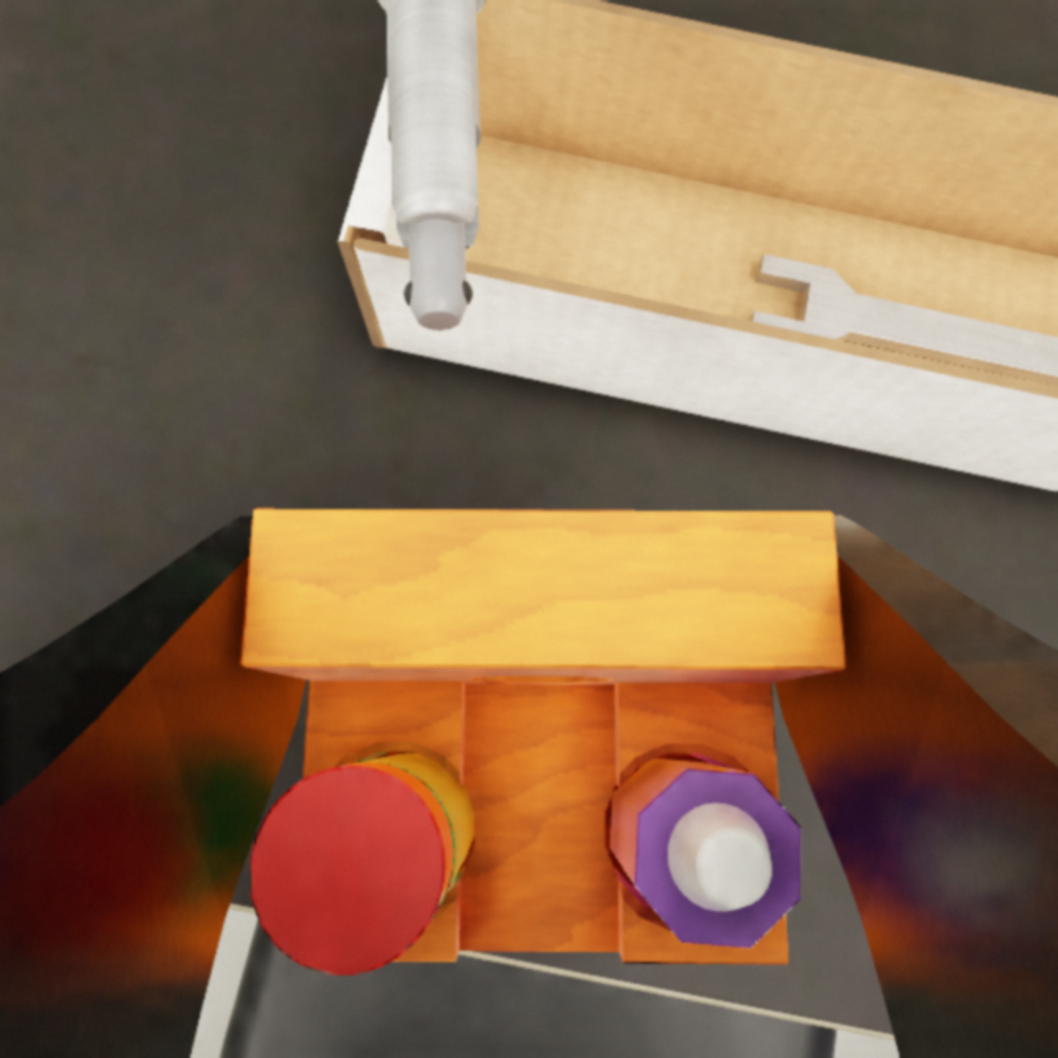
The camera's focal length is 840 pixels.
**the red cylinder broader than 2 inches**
No

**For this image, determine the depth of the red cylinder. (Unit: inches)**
3.0 inches

